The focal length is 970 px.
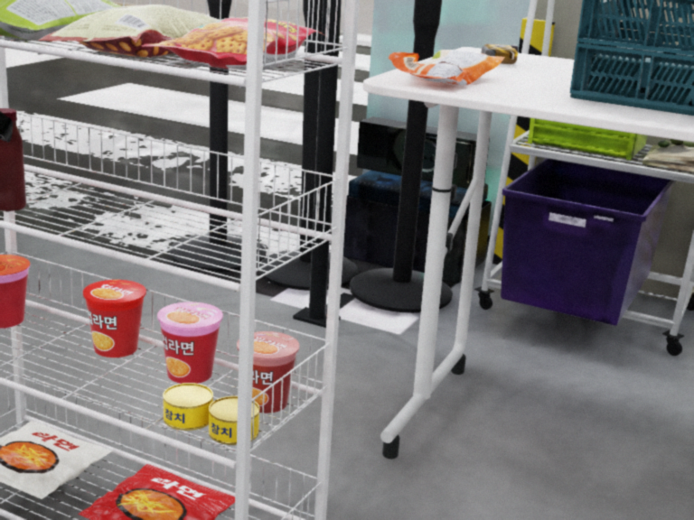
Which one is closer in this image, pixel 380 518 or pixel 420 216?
pixel 380 518

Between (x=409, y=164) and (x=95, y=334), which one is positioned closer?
(x=95, y=334)

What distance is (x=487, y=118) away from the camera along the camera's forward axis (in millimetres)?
2132

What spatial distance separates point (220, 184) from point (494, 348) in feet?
3.210

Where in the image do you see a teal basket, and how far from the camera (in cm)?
(602, 24), 180.3 cm

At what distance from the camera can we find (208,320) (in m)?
1.547

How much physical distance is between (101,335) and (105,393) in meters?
0.591

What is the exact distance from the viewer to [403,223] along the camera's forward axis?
271.8 centimetres

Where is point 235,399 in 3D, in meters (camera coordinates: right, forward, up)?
(-0.167, 1.455, -0.209)

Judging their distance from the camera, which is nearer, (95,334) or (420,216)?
(95,334)

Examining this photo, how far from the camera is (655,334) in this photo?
2.649 meters

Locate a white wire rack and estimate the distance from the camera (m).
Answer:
(243, 442), 1.328 m

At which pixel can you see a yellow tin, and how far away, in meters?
(187, 406), 1.420 meters

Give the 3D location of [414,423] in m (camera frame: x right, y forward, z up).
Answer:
(0.147, 2.127, -0.359)

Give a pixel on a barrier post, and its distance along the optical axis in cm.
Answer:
[406, 288], 275.6 cm

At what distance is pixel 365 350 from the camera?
8.044ft

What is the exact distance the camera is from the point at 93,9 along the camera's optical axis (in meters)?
1.429

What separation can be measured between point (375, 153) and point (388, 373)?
94.0 cm

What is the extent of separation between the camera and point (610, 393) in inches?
91.13

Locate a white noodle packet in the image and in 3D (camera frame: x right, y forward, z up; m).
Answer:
(32, 471), at (-0.550, 1.701, -0.371)

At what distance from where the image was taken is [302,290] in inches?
110.08

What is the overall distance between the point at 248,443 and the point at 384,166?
1.825m
